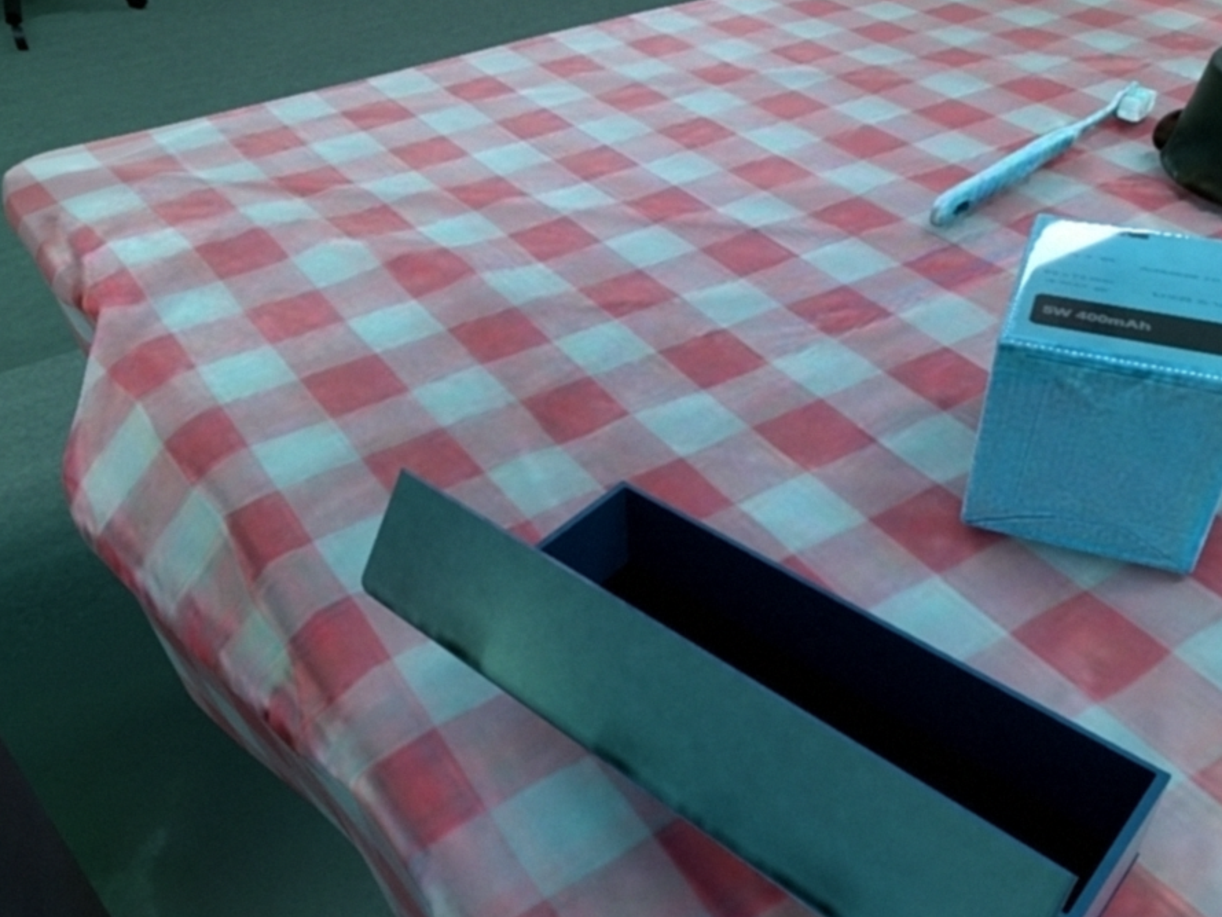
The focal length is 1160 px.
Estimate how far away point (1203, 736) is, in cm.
30.3
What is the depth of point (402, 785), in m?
0.298
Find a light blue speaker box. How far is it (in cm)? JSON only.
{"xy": [1144, 349], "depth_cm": 31.4}
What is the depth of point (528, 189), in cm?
56.0
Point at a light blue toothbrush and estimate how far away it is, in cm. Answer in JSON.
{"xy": [1136, 101], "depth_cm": 58.7}
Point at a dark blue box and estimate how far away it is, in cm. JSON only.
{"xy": [722, 664], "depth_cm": 21.3}
